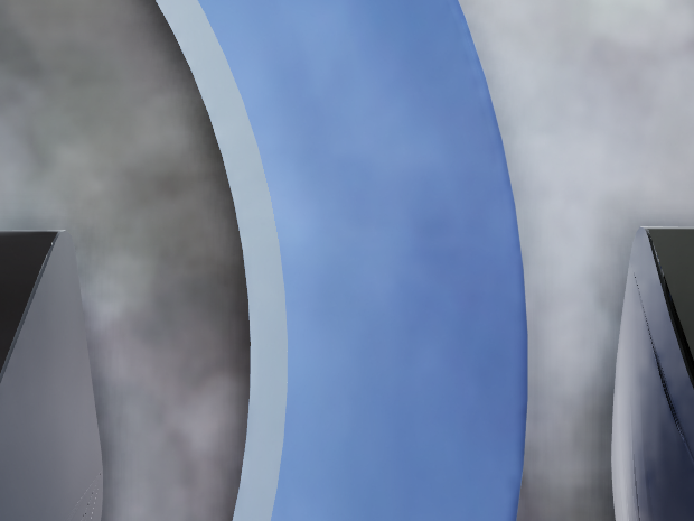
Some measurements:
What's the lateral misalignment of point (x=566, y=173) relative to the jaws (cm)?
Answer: 1.5 centimeters to the right.
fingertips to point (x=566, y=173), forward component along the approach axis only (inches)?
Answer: 0.7 inches.
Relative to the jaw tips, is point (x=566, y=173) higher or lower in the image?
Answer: Higher.
